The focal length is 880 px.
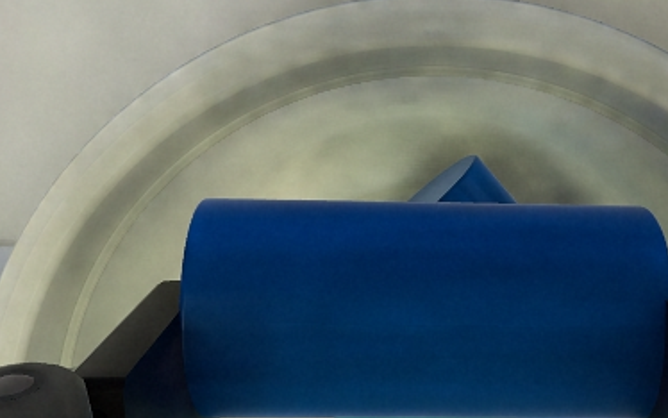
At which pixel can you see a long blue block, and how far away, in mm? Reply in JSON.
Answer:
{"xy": [375, 286], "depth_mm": 106}

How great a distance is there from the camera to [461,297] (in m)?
0.105

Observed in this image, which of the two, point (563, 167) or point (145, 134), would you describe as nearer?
point (145, 134)

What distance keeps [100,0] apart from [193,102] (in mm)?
72

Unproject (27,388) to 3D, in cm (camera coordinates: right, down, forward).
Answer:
(-2.6, 1.5, 7.8)

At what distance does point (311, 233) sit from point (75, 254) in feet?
0.176

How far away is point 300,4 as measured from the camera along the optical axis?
0.632 feet

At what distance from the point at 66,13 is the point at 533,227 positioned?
128mm

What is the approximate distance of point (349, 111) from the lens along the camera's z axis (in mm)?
169

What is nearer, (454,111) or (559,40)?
(559,40)

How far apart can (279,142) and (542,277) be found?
7.9cm

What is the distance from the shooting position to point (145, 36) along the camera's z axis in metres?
0.197

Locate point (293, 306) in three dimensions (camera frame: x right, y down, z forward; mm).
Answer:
(-5, 12, 106)

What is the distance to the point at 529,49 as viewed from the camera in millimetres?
131

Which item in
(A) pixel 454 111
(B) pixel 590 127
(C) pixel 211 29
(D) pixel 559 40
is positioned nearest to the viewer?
(D) pixel 559 40

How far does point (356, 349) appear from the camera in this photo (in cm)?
10.6

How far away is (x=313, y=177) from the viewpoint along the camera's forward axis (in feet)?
0.635

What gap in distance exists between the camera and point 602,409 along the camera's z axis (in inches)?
4.33
